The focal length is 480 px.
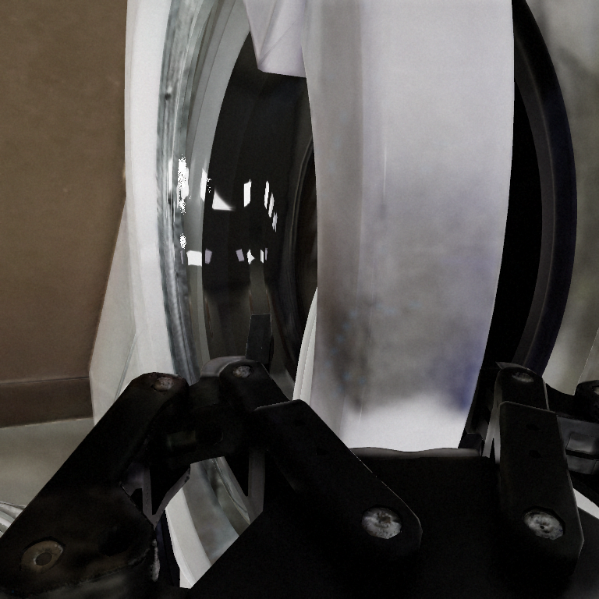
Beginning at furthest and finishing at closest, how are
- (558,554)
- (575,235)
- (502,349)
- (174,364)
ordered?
1. (502,349)
2. (174,364)
3. (575,235)
4. (558,554)

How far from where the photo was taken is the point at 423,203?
111 millimetres

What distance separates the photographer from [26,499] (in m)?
1.212

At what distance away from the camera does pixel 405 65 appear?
105 mm

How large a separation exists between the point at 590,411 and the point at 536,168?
0.734 meters

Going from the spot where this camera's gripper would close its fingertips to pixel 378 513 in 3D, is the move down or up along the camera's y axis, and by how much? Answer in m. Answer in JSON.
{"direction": "down", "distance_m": 0.020}

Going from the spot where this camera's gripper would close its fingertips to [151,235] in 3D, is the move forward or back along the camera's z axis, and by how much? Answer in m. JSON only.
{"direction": "forward", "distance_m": 0.348}

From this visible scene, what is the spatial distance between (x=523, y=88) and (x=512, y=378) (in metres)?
0.148

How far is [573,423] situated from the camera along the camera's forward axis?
0.391 feet

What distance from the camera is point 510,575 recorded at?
72mm

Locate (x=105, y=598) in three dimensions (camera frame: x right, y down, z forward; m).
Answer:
(-0.027, 0.042, 0.068)

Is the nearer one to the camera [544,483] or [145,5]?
[544,483]

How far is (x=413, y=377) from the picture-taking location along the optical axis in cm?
12.5

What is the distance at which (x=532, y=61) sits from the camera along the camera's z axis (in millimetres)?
191

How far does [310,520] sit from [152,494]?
0.153 feet

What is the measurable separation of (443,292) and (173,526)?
387 millimetres

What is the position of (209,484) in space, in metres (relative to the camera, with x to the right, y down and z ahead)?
(-0.077, 0.158, 0.411)

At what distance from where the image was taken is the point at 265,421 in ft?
0.312

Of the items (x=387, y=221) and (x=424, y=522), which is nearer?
(x=424, y=522)

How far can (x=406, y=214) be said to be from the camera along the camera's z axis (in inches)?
4.35

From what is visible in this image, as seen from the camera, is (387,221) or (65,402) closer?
(387,221)

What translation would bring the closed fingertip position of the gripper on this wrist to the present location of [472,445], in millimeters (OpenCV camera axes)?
(66, 58, 61)

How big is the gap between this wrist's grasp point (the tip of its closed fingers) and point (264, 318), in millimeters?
34

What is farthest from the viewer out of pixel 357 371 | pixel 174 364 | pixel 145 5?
pixel 174 364

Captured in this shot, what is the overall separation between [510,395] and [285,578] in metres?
0.072

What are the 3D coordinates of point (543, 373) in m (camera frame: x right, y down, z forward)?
(0.099, 0.030, 0.196)

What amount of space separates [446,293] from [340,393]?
0.038 m
